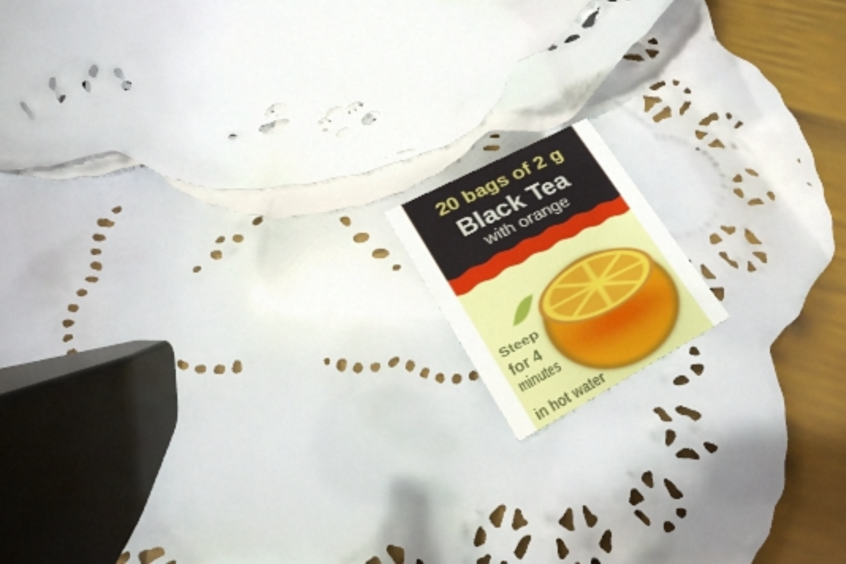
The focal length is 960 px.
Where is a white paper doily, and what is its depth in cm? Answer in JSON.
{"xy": [423, 487], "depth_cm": 19.3}
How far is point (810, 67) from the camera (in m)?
0.252
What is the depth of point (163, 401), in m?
0.110
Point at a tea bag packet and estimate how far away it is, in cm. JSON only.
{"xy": [558, 233], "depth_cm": 21.9}
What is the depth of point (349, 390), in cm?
20.4
